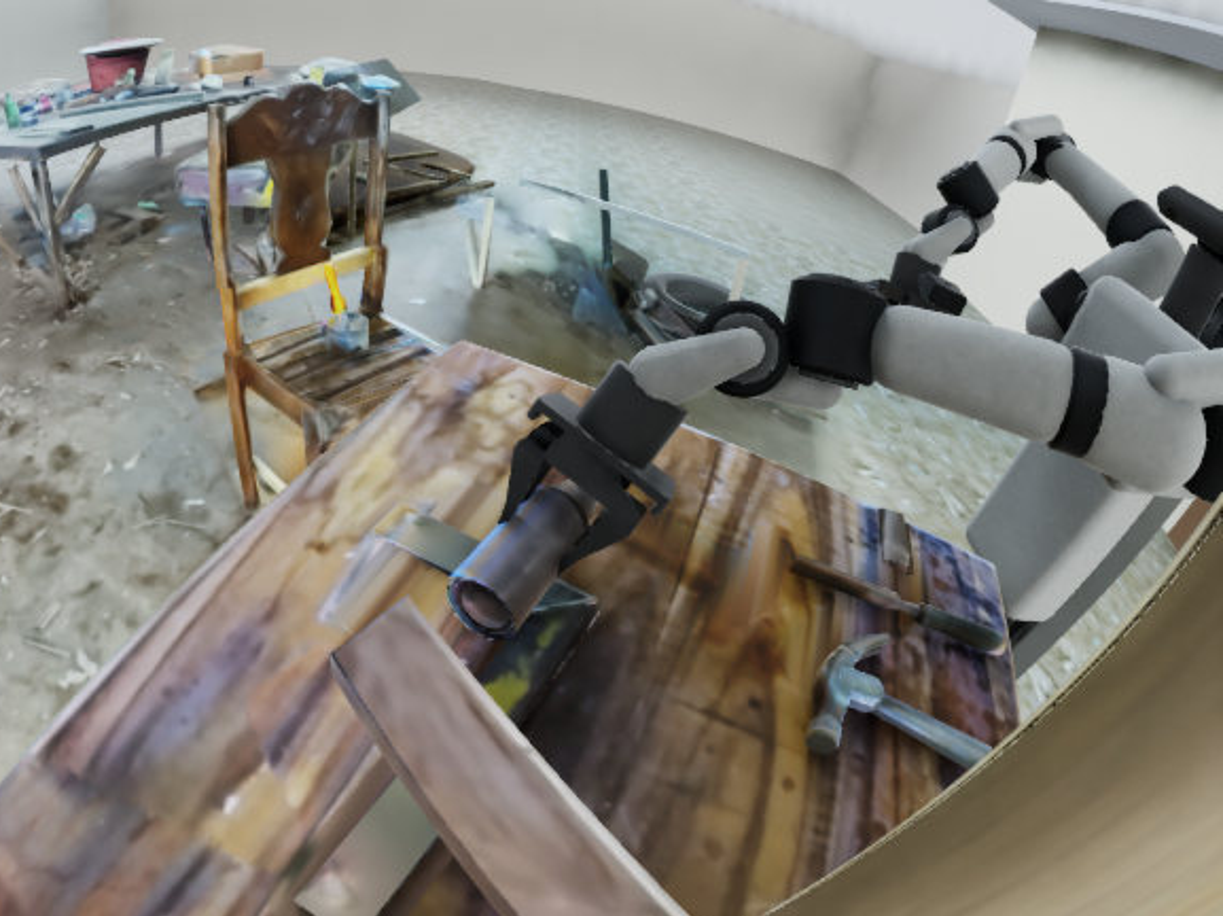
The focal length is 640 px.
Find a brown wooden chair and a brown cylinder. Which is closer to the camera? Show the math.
Brown wooden chair: at (289, 357), depth ≈ 119.7 cm
Brown cylinder: at (497, 575), depth ≈ 38.2 cm
Compare the depths: 38.2 < 119.7
Closer: brown cylinder
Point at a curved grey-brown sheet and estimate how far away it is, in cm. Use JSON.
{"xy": [889, 531], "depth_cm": 61.5}
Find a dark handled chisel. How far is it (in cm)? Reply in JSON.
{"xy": [997, 639], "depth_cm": 50.0}
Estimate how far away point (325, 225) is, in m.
1.152
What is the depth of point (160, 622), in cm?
39.3
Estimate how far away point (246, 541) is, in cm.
46.2
